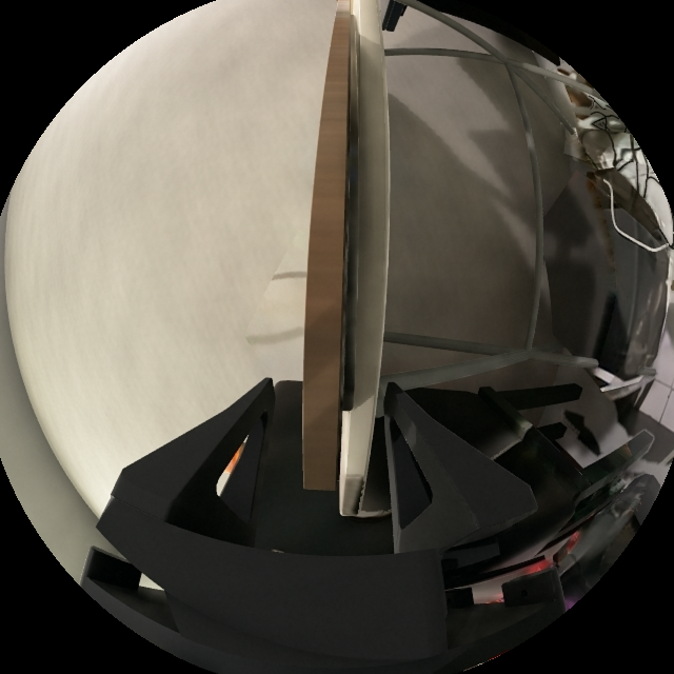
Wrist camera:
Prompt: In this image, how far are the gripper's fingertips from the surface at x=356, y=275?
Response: 5.2 cm

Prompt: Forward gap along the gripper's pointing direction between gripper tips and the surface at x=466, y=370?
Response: 13.1 cm

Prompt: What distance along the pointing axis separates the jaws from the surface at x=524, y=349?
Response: 20.0 cm

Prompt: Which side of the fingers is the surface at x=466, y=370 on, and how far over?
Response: 16.1 cm right

